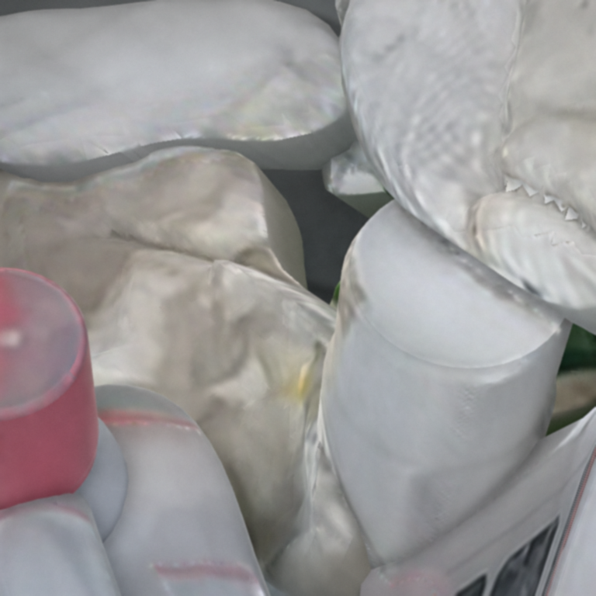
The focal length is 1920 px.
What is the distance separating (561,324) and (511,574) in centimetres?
6.6

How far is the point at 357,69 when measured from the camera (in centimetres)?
47.6

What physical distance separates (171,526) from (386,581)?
136mm

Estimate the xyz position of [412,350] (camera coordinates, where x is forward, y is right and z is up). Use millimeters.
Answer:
(469, 28, -13)

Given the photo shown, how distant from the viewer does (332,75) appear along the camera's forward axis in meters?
0.662

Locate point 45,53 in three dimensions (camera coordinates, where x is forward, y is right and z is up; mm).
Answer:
(636, -84, 81)

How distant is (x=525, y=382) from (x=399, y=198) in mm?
57

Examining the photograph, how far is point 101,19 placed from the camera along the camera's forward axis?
2.130 feet

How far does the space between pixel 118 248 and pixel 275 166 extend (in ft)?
0.264

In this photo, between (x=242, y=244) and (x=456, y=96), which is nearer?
(x=456, y=96)

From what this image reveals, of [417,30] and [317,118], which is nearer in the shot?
[417,30]

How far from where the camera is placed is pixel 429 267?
1.575 feet

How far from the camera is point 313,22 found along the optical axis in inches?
26.57

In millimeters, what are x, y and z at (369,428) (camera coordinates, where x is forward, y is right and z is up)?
(505, 19, -34)

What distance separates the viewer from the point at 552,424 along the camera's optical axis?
66.1 centimetres

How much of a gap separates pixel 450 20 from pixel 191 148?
0.182 metres

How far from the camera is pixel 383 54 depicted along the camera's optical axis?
0.479 metres

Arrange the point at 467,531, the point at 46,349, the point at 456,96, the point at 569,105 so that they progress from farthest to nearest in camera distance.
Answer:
the point at 467,531 → the point at 456,96 → the point at 569,105 → the point at 46,349

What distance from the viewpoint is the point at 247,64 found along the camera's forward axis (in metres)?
0.652

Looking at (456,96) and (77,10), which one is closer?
(456,96)

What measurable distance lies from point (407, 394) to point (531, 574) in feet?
0.177

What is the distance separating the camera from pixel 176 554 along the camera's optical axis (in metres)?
0.428

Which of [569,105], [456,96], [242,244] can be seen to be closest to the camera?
[569,105]
